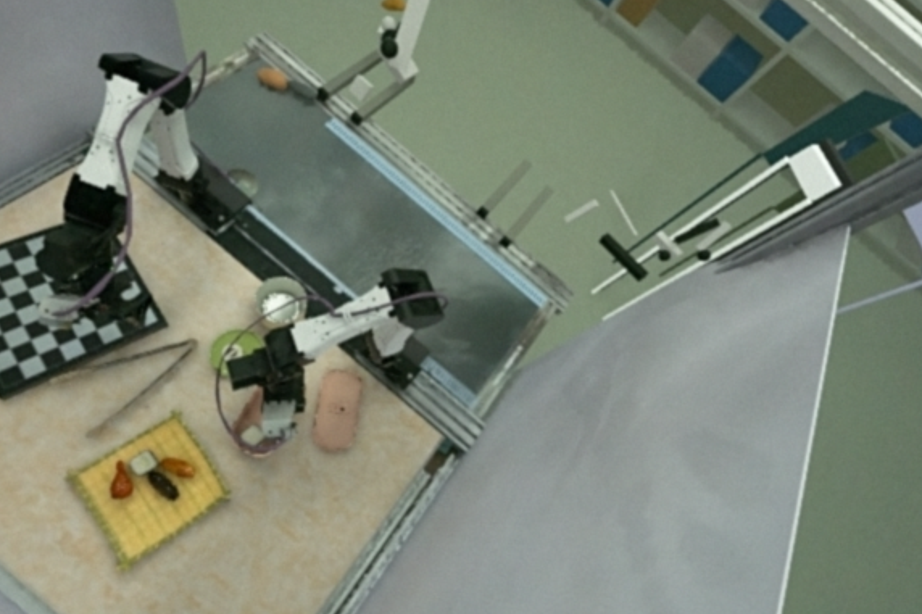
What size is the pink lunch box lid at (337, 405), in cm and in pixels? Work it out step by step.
True span ≈ 19.2 cm
Edge pixels: (330, 451), (344, 369)
Apparent span = √((344 - 330)² + (451 - 369)²) = 83 px
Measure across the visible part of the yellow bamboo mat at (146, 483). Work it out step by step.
True span ≈ 21.6 cm
Edge pixels: (122, 443), (177, 535)
Apparent span = √((177 - 122)² + (535 - 443)²) = 107 px
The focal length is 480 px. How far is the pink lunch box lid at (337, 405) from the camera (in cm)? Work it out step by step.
Depth = focal length × true span / apparent span = 480 × 19.2 / 83 = 111.0 cm
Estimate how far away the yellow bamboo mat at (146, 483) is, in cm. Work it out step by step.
Depth = focal length × true span / apparent span = 480 × 21.6 / 107 = 96.9 cm
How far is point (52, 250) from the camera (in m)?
0.748
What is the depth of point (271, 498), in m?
1.030
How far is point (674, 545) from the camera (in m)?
0.413
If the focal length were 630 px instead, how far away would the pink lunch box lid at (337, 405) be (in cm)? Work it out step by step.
Depth = focal length × true span / apparent span = 630 × 19.2 / 83 = 145.7 cm
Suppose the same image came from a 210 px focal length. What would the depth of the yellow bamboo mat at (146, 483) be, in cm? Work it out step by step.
Depth = focal length × true span / apparent span = 210 × 21.6 / 107 = 42.4 cm
